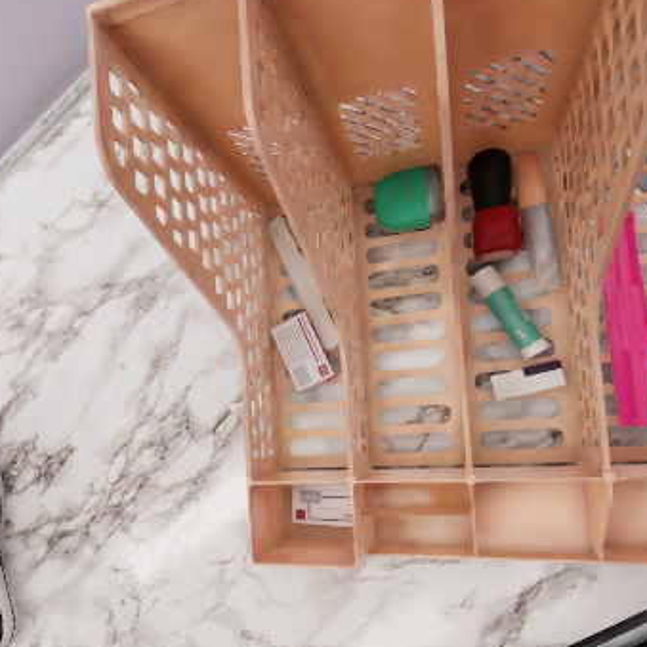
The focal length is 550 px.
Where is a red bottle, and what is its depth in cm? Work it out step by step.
Location: (495, 191)
Opposite edges: (486, 149), (498, 259)
Span in the image = √((498 - 486)² + (259 - 149)²) = 111 px
Physical span ≈ 8.6 cm
Distance from the camera = focal length · physical span / span in the image = 550 · 8.6 / 111 = 42.6 cm
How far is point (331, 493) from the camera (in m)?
0.478
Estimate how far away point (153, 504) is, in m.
0.559
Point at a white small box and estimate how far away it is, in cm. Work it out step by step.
Location: (306, 369)
Opposite edges: (288, 320), (318, 385)
Span in the image = √((318 - 288)² + (385 - 320)²) = 72 px
Physical span ≈ 6.5 cm
Distance from the camera = focal length · physical span / span in the image = 550 · 6.5 / 72 = 49.7 cm
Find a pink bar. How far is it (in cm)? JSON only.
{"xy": [632, 333], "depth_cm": 40.1}
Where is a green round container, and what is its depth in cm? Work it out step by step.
Location: (403, 199)
Opposite edges: (374, 203), (442, 195)
Span in the image = √((442 - 374)² + (203 - 195)²) = 68 px
Physical span ≈ 5.5 cm
Distance from the camera = focal length · physical span / span in the image = 550 · 5.5 / 68 = 44.5 cm
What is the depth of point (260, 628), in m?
0.511
